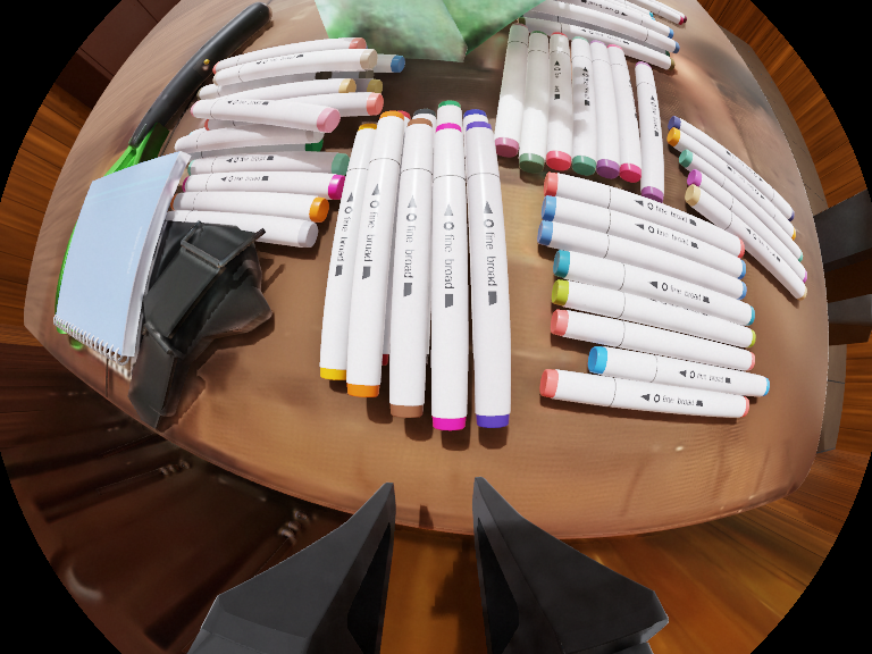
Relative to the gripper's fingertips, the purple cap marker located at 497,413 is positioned 26 millimetres to the right, 18 millimetres up and 27 millimetres forward.
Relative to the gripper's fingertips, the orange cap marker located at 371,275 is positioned 27 millimetres to the left, 72 millimetres up and 50 millimetres forward.
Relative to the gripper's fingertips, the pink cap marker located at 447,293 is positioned 6 millimetres to the right, 64 millimetres up and 45 millimetres forward.
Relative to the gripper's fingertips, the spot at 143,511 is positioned 366 millimetres to the left, 195 millimetres down and 71 millimetres forward.
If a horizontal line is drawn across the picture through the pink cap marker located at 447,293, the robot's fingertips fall below it.
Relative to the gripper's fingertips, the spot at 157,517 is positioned 345 millimetres to the left, 201 millimetres down and 76 millimetres forward.
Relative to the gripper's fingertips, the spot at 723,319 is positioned 180 millimetres to the right, 54 millimetres up and 50 millimetres forward.
